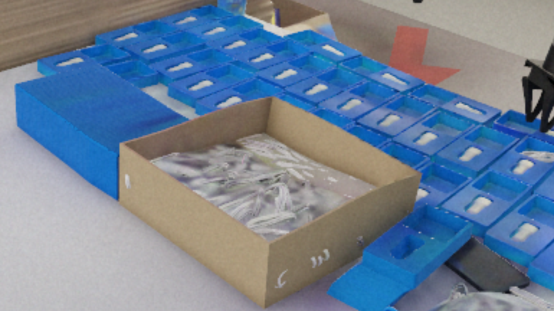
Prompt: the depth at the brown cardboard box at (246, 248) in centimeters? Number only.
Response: 116

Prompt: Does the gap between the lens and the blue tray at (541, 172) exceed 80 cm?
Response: yes

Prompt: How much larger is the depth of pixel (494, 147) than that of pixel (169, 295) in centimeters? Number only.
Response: 43

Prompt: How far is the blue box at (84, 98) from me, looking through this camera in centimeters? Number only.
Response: 148

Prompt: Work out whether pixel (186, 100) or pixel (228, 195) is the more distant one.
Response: pixel (186, 100)

